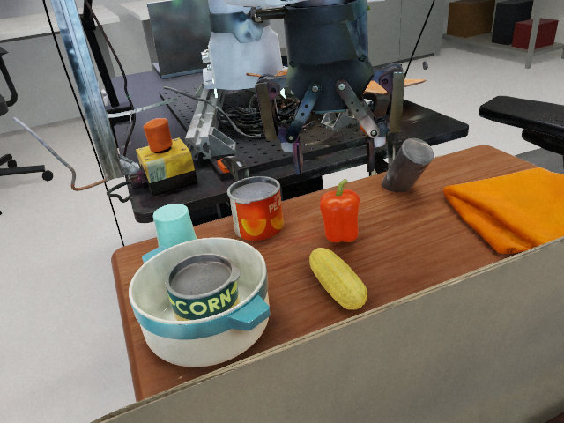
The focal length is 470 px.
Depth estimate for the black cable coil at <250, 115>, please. 85.0 cm
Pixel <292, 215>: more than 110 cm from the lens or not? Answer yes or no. No
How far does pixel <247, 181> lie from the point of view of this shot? 60.1 cm
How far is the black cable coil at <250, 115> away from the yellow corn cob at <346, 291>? 49.4 cm
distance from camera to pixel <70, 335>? 153.2 cm
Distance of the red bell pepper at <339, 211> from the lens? 52.5 cm
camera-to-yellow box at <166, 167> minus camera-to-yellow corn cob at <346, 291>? 26.7 cm
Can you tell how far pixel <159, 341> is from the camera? 39.6 cm
